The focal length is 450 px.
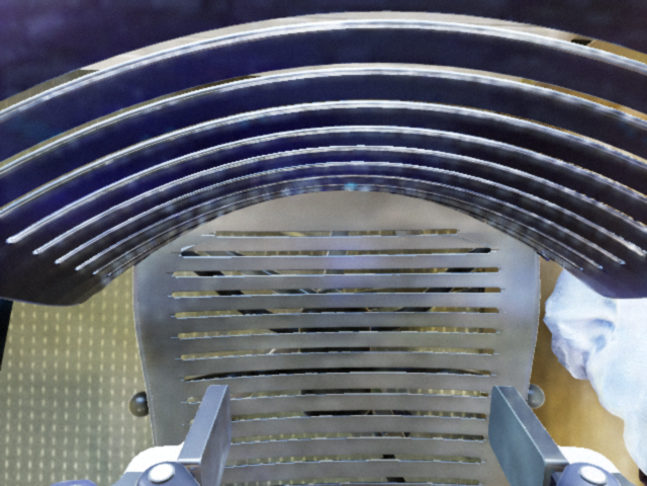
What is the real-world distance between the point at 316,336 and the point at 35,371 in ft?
2.565

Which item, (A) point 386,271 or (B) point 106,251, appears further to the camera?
(A) point 386,271

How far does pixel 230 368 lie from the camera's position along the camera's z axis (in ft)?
1.832

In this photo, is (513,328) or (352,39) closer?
(352,39)

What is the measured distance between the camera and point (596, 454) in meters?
0.119

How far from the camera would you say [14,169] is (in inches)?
7.76

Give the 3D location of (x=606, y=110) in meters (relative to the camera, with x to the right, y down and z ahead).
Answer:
(0.127, -0.059, 0.204)

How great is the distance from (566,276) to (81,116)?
1.870ft

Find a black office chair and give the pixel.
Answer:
[405, 162]

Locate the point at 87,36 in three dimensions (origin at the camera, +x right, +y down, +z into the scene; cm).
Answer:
(-8.2, -7.1, 15.7)

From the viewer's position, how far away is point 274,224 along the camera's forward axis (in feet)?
1.820

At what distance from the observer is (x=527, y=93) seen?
0.673ft

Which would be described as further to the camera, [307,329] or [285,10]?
[307,329]

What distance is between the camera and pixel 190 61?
0.180 meters

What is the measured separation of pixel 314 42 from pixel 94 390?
1054mm

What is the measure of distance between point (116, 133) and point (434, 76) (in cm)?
14.5

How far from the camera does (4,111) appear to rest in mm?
172

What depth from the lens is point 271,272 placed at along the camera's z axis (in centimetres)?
88.2
